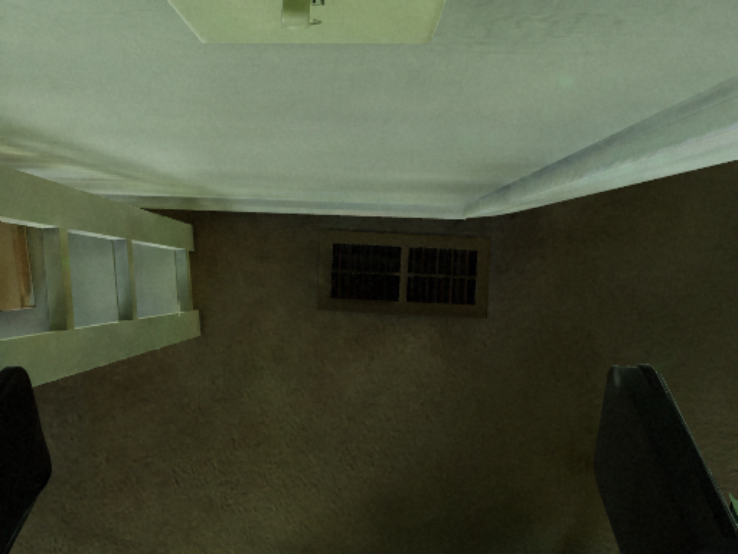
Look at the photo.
The z-distance from the camera to the surface at (596, 295) is 1.41 m.
The range from the camera to the surface at (506, 6) is 0.25 m.
Between the surface at (141, 64) and the surface at (247, 364), the one that lies farther from the camera is the surface at (247, 364).
The camera's distance to the surface at (552, 505) is greater than its distance to the surface at (474, 5) by 1.17 m.
